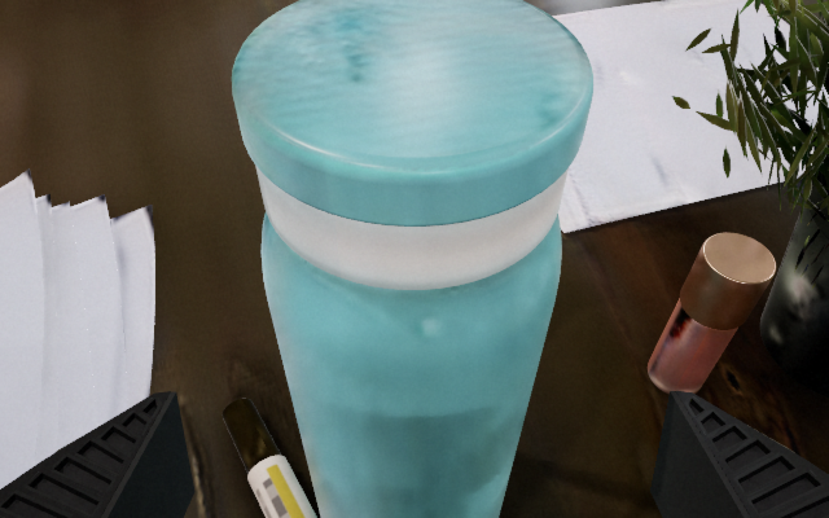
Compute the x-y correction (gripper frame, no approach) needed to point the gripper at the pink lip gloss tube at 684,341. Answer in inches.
4.3 to the right and 2.0 down
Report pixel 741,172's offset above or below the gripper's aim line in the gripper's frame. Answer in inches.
1.1 down
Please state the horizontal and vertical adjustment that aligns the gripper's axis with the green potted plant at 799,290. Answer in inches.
6.3 to the right and 1.3 down
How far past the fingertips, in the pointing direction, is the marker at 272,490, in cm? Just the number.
5.5
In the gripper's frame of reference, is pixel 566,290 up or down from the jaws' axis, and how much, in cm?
6.3 down
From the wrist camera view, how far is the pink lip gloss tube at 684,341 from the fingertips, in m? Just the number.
0.156
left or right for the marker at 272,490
left
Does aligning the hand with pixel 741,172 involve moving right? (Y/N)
Y
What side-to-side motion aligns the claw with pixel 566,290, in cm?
7.7 to the right
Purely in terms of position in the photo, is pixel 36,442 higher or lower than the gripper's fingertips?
lower
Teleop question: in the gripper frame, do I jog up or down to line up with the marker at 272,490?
down
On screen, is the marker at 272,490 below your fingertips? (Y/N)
Y
